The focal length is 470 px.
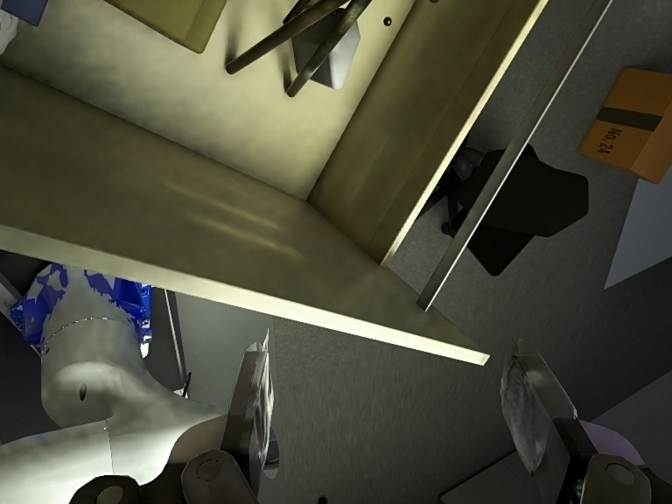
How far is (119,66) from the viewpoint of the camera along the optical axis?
1.272 feet

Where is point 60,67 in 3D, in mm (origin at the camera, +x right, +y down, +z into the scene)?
(-219, -146, 369)

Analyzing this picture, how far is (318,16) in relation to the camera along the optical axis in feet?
0.986

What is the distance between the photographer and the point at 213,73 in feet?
1.394

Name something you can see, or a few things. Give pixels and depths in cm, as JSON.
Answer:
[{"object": "dark rod", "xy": [351, 15], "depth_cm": 29.1}]

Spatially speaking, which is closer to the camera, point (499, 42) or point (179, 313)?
point (499, 42)

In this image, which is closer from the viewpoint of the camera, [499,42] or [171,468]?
[171,468]

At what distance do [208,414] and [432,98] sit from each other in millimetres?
379

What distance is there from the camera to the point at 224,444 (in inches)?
4.24

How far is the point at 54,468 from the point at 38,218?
1.050ft

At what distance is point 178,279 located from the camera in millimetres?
188

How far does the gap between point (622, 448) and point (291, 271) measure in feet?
0.597

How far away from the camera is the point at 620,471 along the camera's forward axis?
0.327ft

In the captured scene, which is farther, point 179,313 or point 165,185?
point 179,313

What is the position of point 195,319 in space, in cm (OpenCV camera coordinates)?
(-25.9, 12.5, 85.4)

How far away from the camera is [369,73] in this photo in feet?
1.639

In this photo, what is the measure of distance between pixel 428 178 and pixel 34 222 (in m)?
0.307

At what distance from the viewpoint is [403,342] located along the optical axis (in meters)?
0.277
